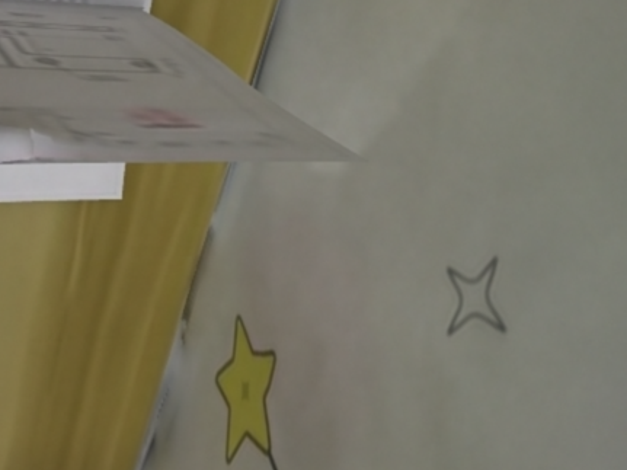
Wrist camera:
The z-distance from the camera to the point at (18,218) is 18.5 inches.
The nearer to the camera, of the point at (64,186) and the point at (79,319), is the point at (64,186).
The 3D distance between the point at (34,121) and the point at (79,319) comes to 13.2 inches.
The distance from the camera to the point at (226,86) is 12.4 inches.
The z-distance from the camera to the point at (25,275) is 19.6 inches.
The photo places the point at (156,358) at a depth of 23.8 inches.
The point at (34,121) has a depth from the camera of 9.1 inches.
